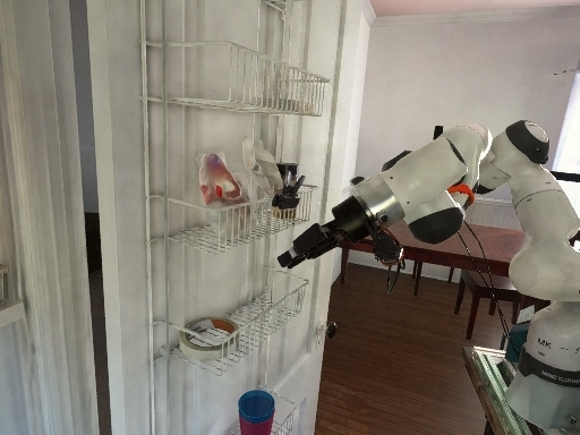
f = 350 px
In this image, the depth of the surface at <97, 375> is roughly 201.2 centimeters.
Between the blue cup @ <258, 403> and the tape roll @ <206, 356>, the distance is 30.9 centimeters.
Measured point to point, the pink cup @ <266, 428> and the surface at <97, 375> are 173.7 centimeters apart.
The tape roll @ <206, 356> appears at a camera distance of 54.3 centimeters.
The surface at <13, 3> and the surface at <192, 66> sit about 21.7 centimeters from each other.
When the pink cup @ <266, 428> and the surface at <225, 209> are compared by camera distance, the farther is the pink cup @ <266, 428>.
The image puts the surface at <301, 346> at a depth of 106.9 centimeters.
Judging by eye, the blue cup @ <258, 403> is 77.4 centimeters from the camera.
